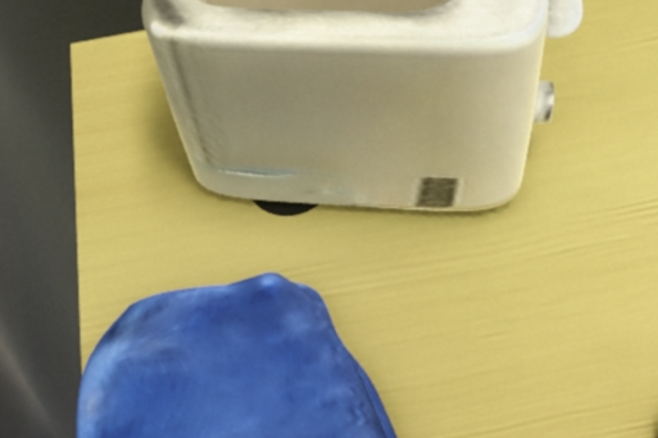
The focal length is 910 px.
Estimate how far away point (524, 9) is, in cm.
46.2
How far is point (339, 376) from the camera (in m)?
0.509
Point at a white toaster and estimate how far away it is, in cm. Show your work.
Position in the image: (439, 97)
Endpoints: (150, 45), (544, 45)
Apparent size = 544 - 150 = 394 px
True size ≈ 20.9 cm
Depth = focal length * true size / apparent size = 910 * 20.9 / 394 = 48.3 cm
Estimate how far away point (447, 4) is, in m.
0.468
